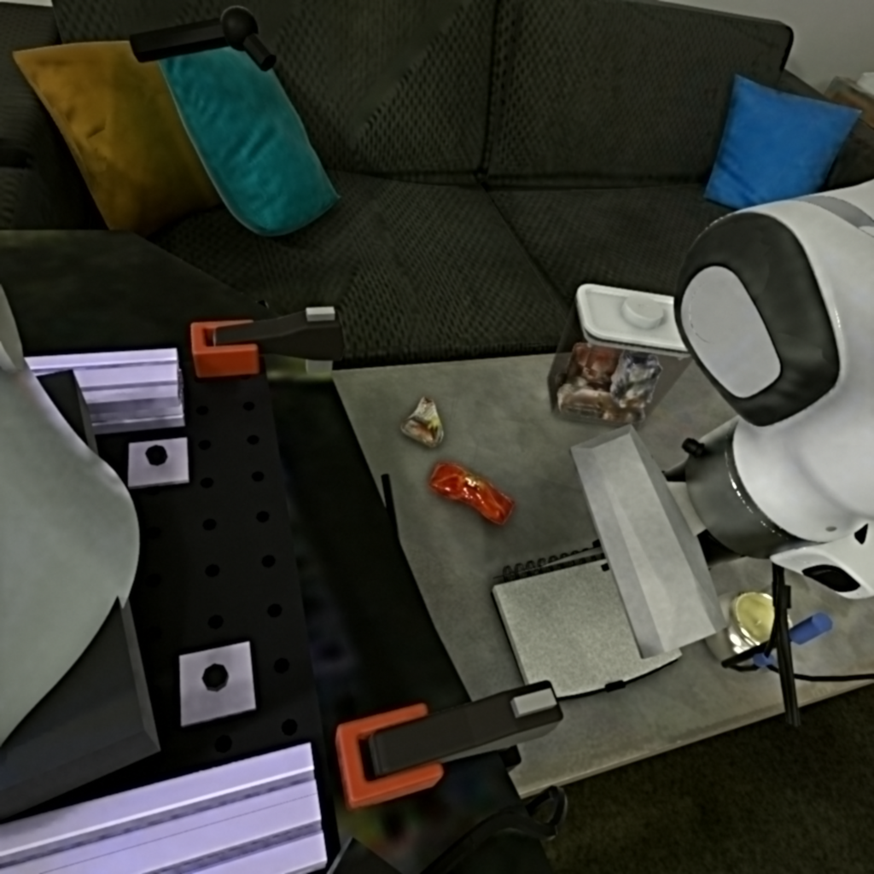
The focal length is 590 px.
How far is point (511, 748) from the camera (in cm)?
28.8
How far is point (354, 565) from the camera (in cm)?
30.6
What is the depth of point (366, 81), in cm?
112.8
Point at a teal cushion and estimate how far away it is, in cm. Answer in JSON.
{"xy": [241, 140], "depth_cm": 87.7}
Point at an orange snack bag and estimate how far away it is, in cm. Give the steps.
Position in the image: (478, 490)
Edges: (434, 471), (511, 511)
Apparent span = √((511 - 434)² + (511 - 471)²) = 87 px
Physical span ≈ 10.4 cm
Depth = focal length × physical span / apparent span = 590 × 10.4 / 87 = 70.5 cm
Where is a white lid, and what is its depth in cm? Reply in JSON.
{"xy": [640, 320], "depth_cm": 73.6}
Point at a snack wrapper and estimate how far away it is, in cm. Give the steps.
Position in the image: (422, 419)
Edges: (413, 413), (442, 436)
Apparent span = √((442 - 413)² + (436 - 413)²) = 37 px
Physical span ≈ 4.8 cm
Depth = focal length × physical span / apparent span = 590 × 4.8 / 37 = 76.5 cm
